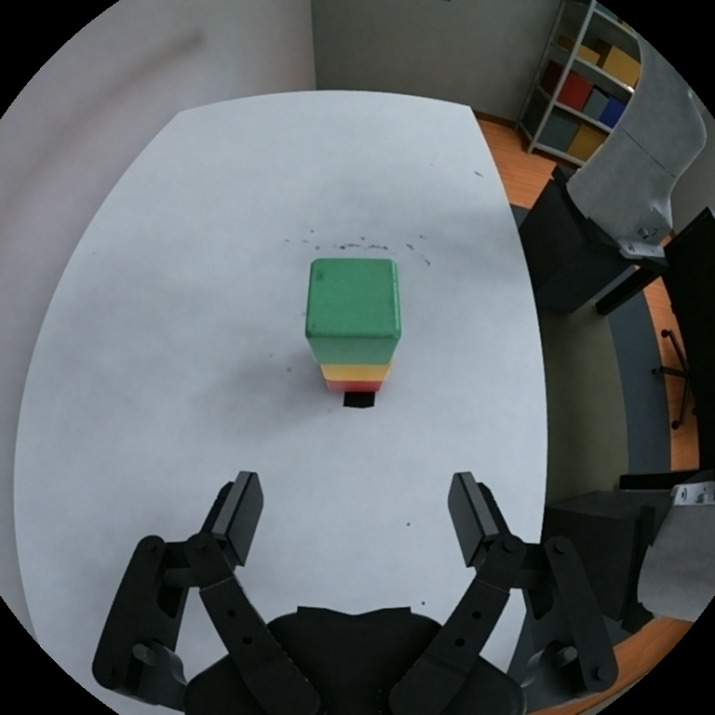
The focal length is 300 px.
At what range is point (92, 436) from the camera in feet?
0.827

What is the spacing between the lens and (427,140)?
1.386 ft

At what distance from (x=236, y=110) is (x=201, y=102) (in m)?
0.304

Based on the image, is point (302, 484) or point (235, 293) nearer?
point (302, 484)

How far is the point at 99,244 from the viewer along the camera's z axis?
1.142 ft

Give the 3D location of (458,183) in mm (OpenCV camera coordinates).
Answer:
(155, -266, 381)

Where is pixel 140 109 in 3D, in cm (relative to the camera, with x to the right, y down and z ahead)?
(-50.1, -57.2, 37.3)

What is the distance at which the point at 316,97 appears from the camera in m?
0.486

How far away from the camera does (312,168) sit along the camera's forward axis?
1.264 ft

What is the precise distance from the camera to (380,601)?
213mm

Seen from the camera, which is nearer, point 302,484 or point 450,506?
point 450,506

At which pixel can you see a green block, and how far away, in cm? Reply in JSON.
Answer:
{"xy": [344, 296], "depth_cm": 14.8}

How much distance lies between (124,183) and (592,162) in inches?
32.66

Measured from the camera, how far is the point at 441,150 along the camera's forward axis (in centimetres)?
41.2

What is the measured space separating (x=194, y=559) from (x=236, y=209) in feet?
1.361

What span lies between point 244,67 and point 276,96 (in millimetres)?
610

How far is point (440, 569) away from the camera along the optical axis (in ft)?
0.734

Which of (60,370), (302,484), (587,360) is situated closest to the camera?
(302,484)
